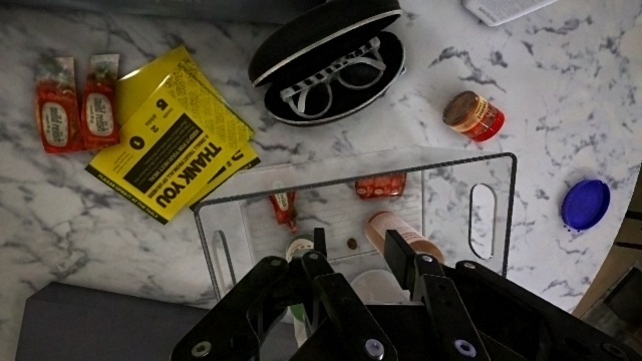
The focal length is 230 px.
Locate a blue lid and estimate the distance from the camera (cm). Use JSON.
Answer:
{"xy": [586, 197], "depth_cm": 38.1}

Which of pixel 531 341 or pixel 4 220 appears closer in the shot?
pixel 531 341

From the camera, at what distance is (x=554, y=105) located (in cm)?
33.6

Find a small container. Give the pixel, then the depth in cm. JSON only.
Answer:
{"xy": [465, 119], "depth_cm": 27.2}

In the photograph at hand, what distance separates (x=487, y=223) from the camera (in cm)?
36.1

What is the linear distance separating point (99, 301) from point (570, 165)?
26.42 inches

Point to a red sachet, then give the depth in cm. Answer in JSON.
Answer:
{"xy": [106, 135], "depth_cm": 24.0}

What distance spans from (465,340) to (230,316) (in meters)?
0.072

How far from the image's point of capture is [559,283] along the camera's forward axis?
0.420 meters

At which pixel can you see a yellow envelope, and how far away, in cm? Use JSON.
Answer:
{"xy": [182, 118], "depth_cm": 25.3}

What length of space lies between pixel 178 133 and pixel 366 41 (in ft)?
0.764

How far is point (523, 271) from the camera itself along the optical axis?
1.304ft

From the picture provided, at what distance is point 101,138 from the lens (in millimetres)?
240

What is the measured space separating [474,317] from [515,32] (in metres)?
0.366

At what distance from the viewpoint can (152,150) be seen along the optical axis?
255 mm

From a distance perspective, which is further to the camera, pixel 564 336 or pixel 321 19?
pixel 321 19

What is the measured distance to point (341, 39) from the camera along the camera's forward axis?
256mm

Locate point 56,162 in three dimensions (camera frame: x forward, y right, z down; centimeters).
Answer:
(24.4, -27.7, -1.8)

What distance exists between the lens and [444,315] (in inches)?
2.96

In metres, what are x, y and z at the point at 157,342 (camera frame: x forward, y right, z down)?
(0.279, -0.195, 0.193)

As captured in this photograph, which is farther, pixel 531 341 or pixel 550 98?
pixel 550 98

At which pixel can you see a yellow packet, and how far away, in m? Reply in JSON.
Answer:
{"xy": [126, 94], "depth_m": 0.241}

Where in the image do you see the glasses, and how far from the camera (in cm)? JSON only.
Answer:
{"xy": [311, 93], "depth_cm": 26.0}
